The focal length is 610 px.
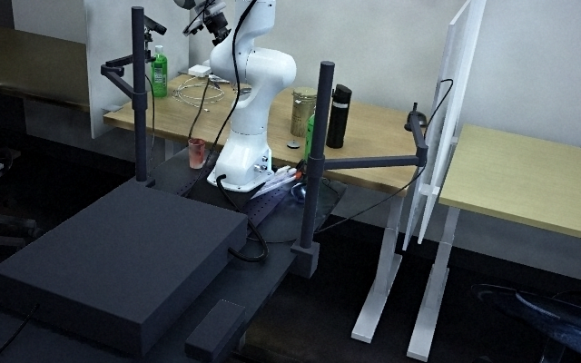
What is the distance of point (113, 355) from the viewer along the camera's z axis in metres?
1.226

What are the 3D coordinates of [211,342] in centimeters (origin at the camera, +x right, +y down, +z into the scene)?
(-16.0, 32.5, 123.7)

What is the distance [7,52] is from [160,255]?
1974 mm

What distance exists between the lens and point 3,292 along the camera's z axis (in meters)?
1.306

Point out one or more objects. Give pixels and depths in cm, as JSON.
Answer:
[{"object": "black thermos bottle", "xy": [332, 140], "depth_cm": 222.4}, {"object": "dark cable", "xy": [217, 78], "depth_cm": 274.9}, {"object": "red cup", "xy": [193, 154], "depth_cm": 199.0}]

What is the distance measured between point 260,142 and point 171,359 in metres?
0.776

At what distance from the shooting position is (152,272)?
1335 millimetres

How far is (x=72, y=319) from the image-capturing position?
1.257 meters

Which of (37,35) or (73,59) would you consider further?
(37,35)

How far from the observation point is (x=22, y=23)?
10.877ft

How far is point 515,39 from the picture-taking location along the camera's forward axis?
2.484m

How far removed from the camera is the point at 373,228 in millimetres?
3061

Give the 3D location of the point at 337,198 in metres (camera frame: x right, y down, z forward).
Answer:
(0.147, 0.053, 1.923)

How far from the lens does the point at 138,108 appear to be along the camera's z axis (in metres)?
1.743

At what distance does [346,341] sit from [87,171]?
6.136ft

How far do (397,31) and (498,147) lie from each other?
0.668 metres

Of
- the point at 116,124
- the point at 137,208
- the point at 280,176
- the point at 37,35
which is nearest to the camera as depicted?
the point at 137,208

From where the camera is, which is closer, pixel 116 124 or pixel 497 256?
pixel 116 124
